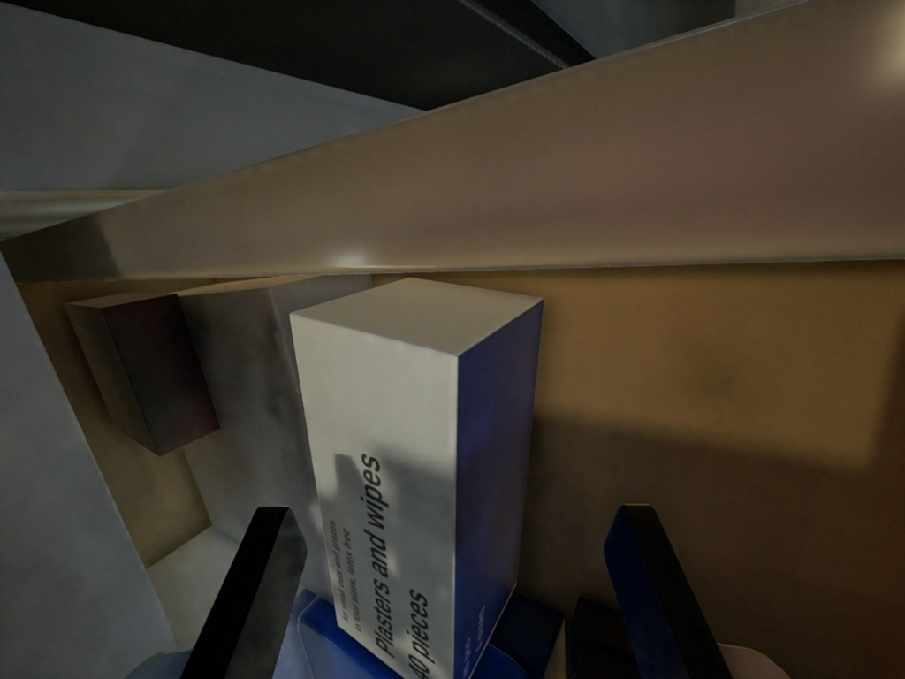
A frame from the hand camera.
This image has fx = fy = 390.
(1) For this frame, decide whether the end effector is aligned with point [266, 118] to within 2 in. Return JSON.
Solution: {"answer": false}
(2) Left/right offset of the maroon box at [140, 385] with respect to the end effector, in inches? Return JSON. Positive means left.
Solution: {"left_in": 4.9}
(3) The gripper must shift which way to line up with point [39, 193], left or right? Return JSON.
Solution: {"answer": "left"}
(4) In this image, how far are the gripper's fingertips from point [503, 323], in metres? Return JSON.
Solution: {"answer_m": 0.046}
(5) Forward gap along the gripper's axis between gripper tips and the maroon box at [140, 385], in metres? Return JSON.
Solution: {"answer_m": 0.055}
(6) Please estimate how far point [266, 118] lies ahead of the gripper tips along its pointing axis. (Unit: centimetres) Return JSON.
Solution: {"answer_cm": 8.4}
